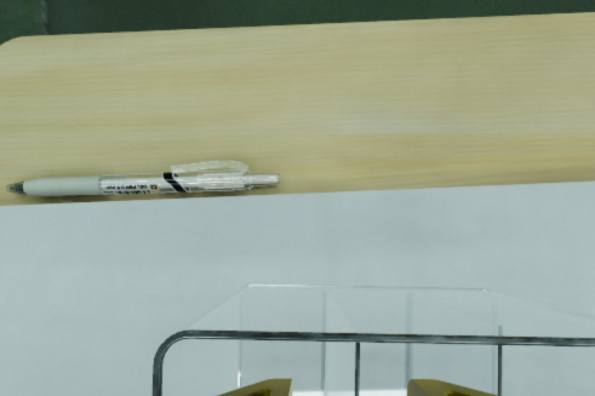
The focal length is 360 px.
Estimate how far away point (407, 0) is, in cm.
84.3
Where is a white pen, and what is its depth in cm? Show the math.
Pixel: (161, 181)
Endpoints: (14, 182), (281, 173)
Size in the image = sqrt((281 - 14)^2 + (182 - 173)^2) = 267 px
Actual size ≈ 14.1 cm
Depth = focal length * actual size / size in the image = 360 * 14.1 / 267 = 19.0 cm
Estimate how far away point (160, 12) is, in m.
0.847
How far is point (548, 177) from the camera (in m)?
0.199
